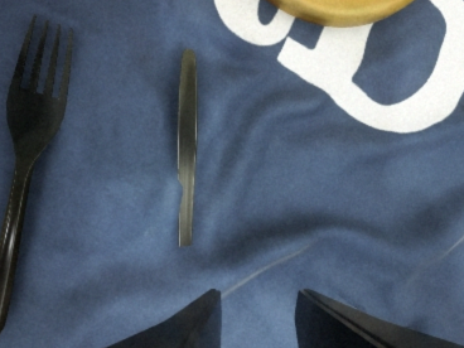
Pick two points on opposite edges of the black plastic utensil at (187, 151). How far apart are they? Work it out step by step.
True size ≈ 9.6 cm
Edge pixels: (187, 49), (187, 245)
Apparent size = 245 − 49 = 196 px
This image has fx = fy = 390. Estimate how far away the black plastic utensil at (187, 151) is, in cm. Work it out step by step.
Distance from the camera = focal length × true size ÷ apparent size = 390 × 9.6 ÷ 196 = 19.1 cm
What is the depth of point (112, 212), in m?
0.192
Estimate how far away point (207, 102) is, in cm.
19.7
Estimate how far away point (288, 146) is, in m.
0.216
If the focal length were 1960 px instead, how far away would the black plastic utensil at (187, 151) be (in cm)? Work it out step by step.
Distance from the camera = focal length × true size ÷ apparent size = 1960 × 9.6 ÷ 196 = 96.0 cm
